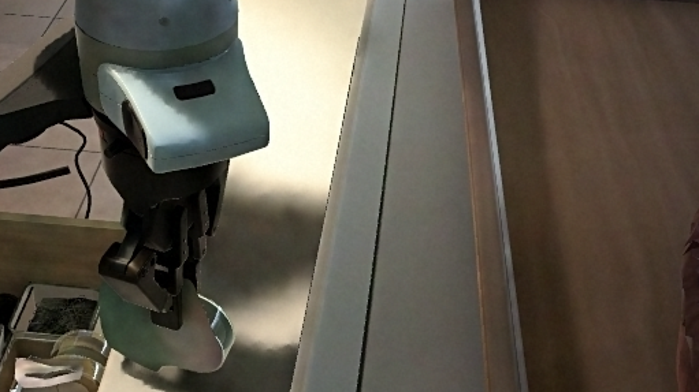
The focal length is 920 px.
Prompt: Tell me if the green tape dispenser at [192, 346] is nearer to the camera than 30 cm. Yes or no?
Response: no

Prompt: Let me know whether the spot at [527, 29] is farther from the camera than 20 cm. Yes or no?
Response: yes

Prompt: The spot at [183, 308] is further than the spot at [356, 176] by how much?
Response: Roughly 24.9 cm farther from the camera.

